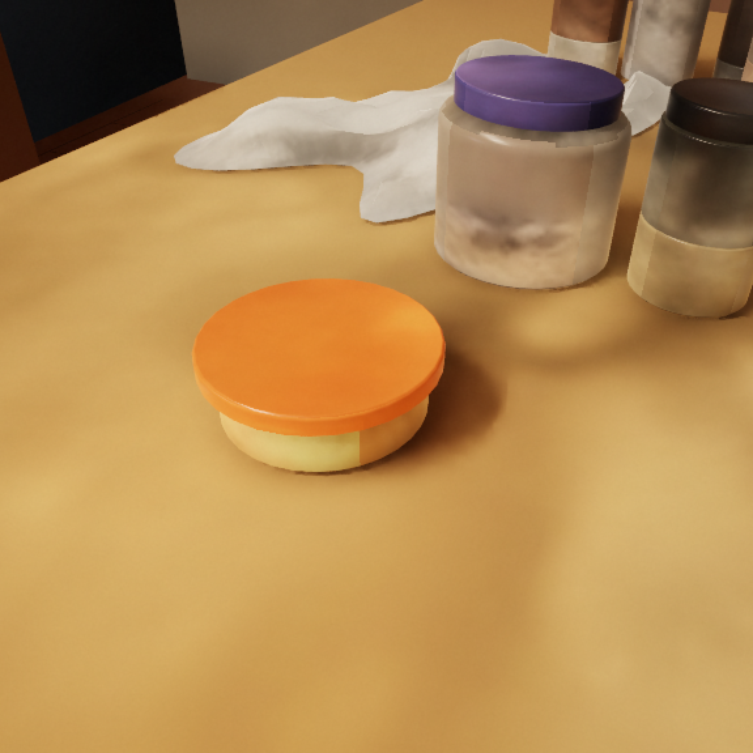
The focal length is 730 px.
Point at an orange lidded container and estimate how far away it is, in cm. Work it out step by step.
Pixel: (290, 354)
Endpoints: (194, 375), (441, 375)
Span in pixels = 441 - 194 = 247 px
True span: about 7.2 cm
Distance = focal length * true span / span in pixels = 730 * 7.2 / 247 = 21.3 cm
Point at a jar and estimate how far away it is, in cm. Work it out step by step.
Pixel: (707, 145)
Endpoints: (688, 316), (741, 81)
Span in pixels = sqrt((741 - 688)^2 + (316 - 81)^2) = 241 px
True span: about 9.5 cm
Distance = focal length * true span / span in pixels = 730 * 9.5 / 241 = 28.8 cm
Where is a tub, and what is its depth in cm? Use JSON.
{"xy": [510, 133], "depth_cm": 28.2}
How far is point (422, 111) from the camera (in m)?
0.460
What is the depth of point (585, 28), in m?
0.571
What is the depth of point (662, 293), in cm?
30.7
